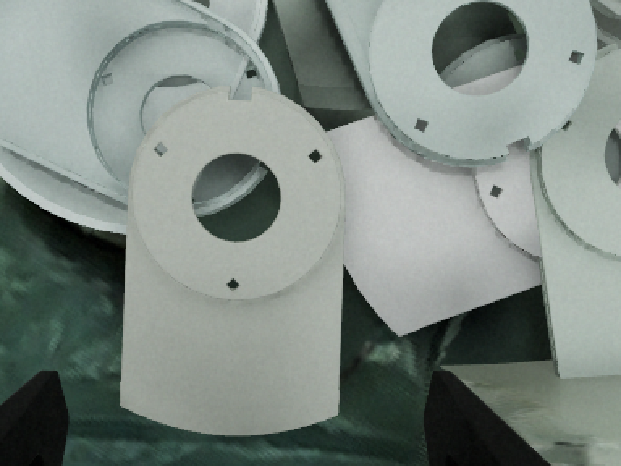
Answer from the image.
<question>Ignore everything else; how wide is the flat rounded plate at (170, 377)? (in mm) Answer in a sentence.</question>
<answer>The flat rounded plate at (170, 377) is approximately 54 millimeters in width.</answer>
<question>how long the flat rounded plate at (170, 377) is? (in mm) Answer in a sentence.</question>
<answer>The longest side of the flat rounded plate at (170, 377) is approximately 85 millimeters.</answer>
